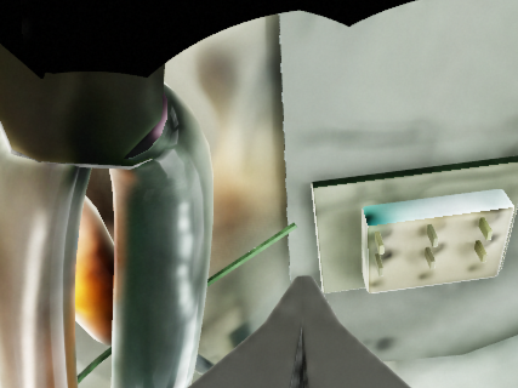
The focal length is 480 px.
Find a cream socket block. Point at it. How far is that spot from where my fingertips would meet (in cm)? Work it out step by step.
Where the fingertips would meet: at (304, 294), depth ≈ 12.7 cm
Cream socket block: at (440, 228), depth ≈ 15.5 cm
Forward = object depth − fingertip depth = 15.5 − 12.7 = 2.8 cm
Right of the fingertips ≈ 4.4 cm
Down from the fingertips ≈ -1.7 cm
Distance = √(forward² + right² + down²) = √(2.8² + 4.4² + (-1.7)²) = 5.5 cm
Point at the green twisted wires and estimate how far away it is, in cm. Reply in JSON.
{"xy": [289, 228], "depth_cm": 15.2}
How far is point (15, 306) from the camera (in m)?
0.103
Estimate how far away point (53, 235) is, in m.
0.098
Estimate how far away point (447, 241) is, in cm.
16.0
